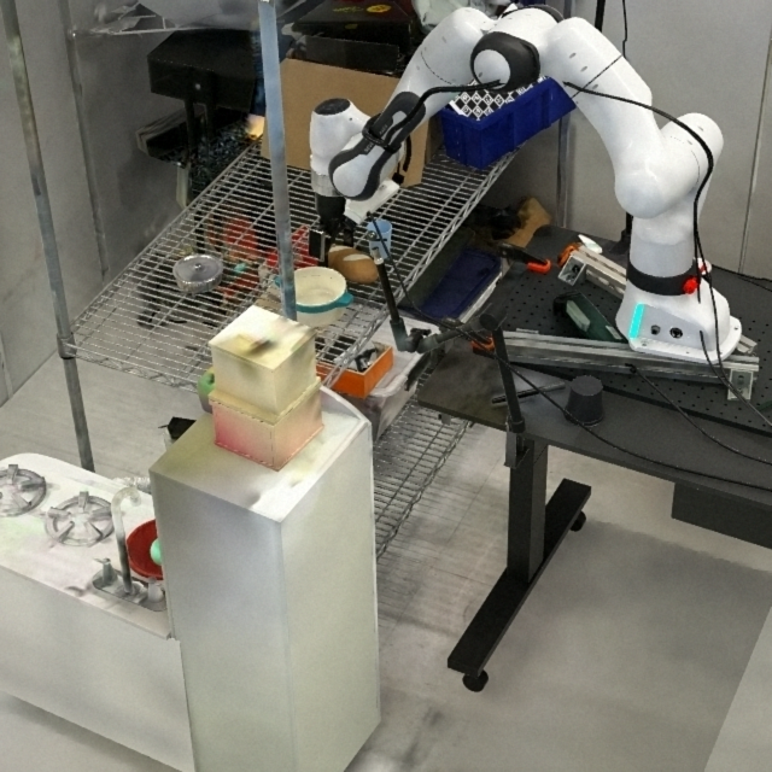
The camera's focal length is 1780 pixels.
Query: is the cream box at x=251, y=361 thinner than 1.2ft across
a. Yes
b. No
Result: a. Yes
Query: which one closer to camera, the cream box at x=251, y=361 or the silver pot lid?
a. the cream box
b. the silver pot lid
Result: a. the cream box
